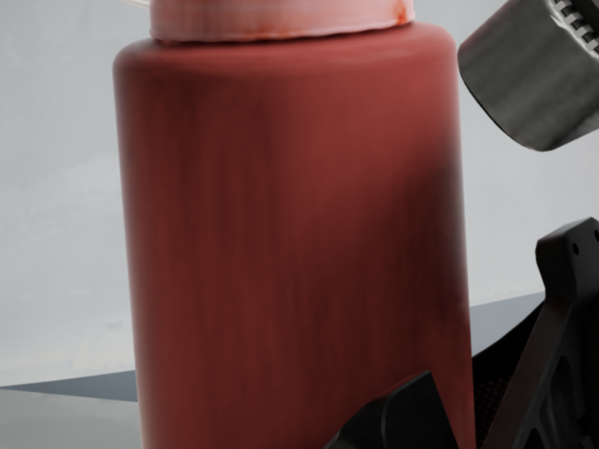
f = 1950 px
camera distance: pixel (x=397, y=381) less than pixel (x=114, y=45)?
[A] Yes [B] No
[A]
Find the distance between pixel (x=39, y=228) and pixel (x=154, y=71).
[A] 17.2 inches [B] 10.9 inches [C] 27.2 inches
[A]
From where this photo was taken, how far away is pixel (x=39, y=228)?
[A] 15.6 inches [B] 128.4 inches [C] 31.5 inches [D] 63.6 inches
[C]
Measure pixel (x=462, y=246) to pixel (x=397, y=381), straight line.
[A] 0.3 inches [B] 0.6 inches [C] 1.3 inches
[C]
